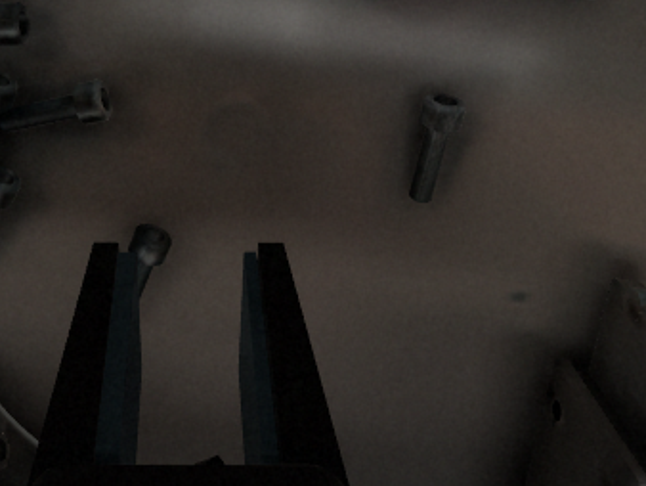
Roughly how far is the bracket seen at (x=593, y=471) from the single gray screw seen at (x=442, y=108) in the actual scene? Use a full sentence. From the bracket seen at (x=593, y=471) to the single gray screw seen at (x=442, y=108) it is 9.3cm.
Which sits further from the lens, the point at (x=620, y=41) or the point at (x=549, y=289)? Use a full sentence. Comparing the point at (x=549, y=289) with the point at (x=620, y=41), the object at greater depth is the point at (x=549, y=289).
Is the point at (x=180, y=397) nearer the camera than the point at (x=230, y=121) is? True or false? false
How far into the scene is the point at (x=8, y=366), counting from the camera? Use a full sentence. Seen from the camera, the point at (x=8, y=366) lies at a depth of 20.9cm.
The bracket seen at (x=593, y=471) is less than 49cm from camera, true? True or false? true
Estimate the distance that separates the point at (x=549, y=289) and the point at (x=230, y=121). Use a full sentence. The segment joining the point at (x=549, y=289) and the point at (x=230, y=121) has a length of 9.4cm.
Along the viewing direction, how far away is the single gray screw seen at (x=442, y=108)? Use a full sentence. The camera sees the single gray screw seen at (x=442, y=108) at a depth of 18.1cm.
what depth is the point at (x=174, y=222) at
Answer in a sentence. The camera's distance to the point at (x=174, y=222) comes out to 19.6cm.
